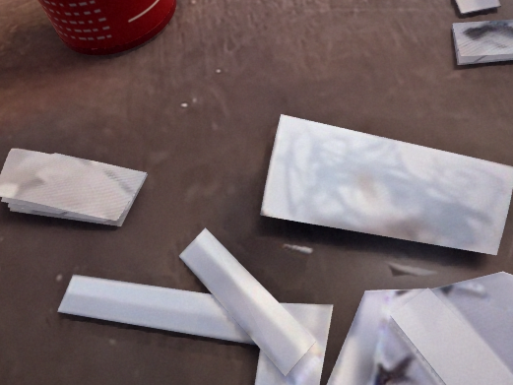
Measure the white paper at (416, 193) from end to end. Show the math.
Actual span ≈ 7.7 cm
Edges: (269, 164), (507, 212)
Span in the image = √((507 - 269)² + (212 - 164)²) = 243 px
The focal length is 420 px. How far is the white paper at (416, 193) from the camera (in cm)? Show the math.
Depth = focal length · actual span / span in the image = 420 · 7.7 / 243 = 13.3 cm
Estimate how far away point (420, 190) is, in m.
0.14
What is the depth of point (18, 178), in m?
0.17
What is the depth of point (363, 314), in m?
0.13
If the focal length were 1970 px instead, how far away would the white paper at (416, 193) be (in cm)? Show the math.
Depth = focal length · actual span / span in the image = 1970 · 7.7 / 243 = 62.4 cm
